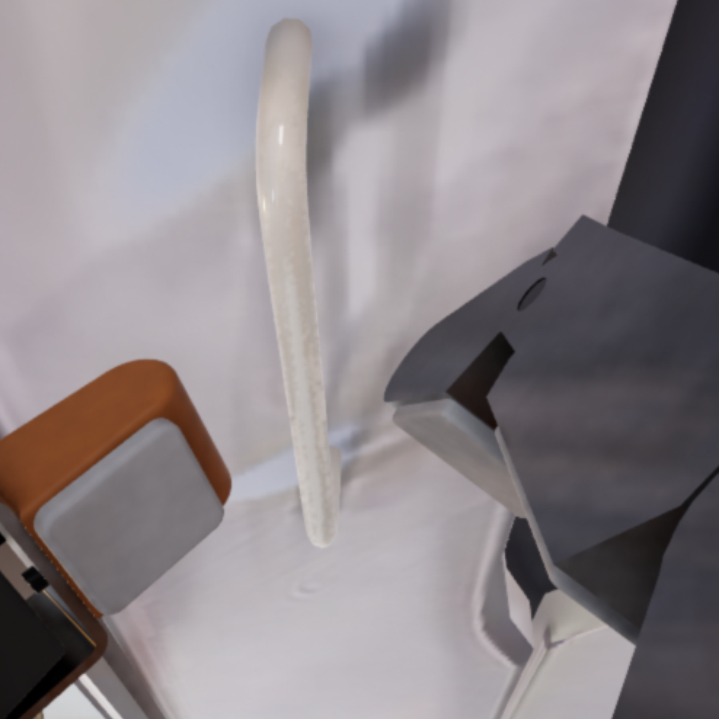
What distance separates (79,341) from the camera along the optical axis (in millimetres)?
163

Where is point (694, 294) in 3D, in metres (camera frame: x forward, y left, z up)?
(0.075, -0.027, 0.005)

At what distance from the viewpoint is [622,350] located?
0.079 metres

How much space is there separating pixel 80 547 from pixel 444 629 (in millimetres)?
173

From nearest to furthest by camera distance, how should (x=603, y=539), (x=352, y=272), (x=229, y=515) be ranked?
1. (x=603, y=539)
2. (x=352, y=272)
3. (x=229, y=515)

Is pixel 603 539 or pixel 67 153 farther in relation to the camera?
pixel 67 153

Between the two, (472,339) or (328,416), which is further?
(328,416)

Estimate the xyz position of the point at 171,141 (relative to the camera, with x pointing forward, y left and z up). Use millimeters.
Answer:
(127, 25, 29)

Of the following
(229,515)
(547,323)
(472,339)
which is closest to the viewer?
(547,323)

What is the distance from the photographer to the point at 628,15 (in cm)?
11.2

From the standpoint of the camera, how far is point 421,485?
0.207 meters

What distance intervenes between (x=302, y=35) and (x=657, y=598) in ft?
0.266

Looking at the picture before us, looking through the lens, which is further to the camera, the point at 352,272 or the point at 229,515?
the point at 229,515

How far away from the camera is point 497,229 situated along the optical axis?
0.463 feet

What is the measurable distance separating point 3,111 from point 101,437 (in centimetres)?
4.5

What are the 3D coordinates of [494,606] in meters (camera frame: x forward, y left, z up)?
(0.266, -0.038, -0.070)

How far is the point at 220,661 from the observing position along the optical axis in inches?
12.00

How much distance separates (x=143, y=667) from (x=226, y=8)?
0.250 meters

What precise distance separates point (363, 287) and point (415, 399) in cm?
2.9

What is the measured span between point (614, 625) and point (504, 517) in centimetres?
15.1

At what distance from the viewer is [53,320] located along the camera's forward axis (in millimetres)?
159

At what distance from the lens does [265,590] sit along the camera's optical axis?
0.255 m

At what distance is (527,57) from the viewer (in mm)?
117
